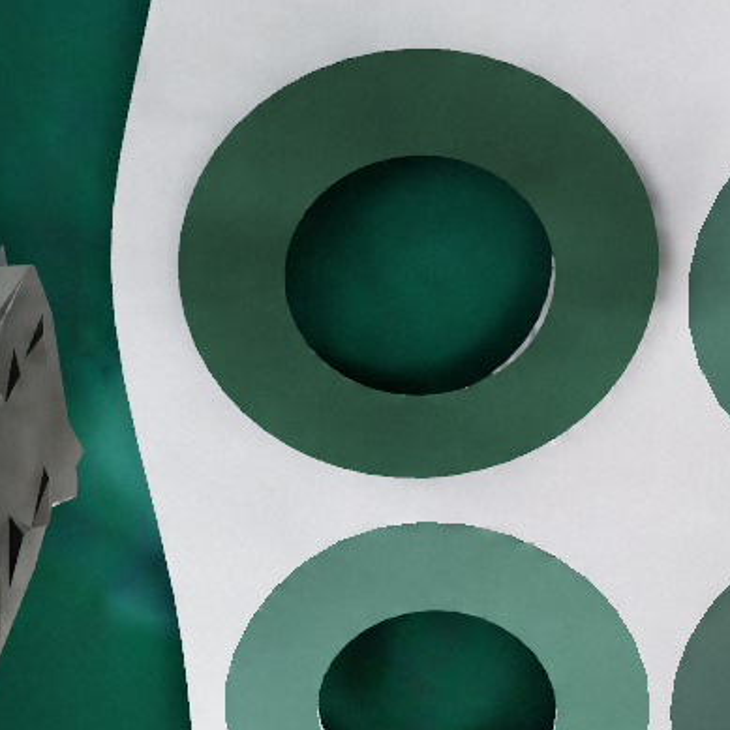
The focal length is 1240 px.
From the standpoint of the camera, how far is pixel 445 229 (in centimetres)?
8.5

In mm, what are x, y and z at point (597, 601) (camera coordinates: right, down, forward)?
(18, 18, 95)

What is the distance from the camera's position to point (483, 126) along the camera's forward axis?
0.252ft

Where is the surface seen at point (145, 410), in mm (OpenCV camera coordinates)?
(-15, 3, 88)

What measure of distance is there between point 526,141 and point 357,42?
0.041 ft

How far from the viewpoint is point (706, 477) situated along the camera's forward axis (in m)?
0.091

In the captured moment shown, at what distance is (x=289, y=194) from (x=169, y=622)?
0.039 m

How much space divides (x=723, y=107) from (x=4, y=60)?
0.047m

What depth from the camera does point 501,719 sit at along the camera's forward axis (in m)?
0.104

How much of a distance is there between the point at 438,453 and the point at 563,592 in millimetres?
15

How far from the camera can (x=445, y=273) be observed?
8.6 centimetres

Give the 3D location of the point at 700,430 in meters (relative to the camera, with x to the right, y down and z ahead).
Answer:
(0.024, 0.005, 0.089)

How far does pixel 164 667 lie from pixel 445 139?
50mm

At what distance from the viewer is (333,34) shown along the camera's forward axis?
0.075m

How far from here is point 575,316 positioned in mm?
84

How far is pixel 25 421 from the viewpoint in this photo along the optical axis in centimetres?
6.5

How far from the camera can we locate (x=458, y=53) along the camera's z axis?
0.074 metres
